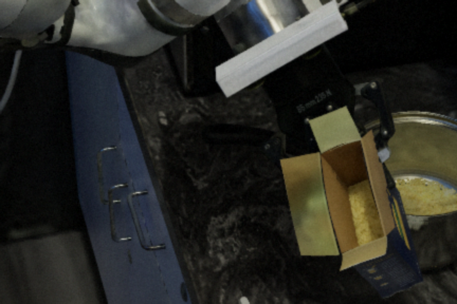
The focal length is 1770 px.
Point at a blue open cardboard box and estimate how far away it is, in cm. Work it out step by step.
Position in the image: (368, 239)
Edge pixels: (321, 116), (365, 279)
Span in the image = √((365 − 321)² + (279 − 116)²) = 169 px
True span ≈ 16.2 cm
Depth = focal length × true span / span in the image = 1770 × 16.2 / 169 = 169.7 cm
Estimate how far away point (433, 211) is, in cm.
200.7
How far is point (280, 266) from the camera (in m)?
1.955
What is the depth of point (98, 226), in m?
2.916
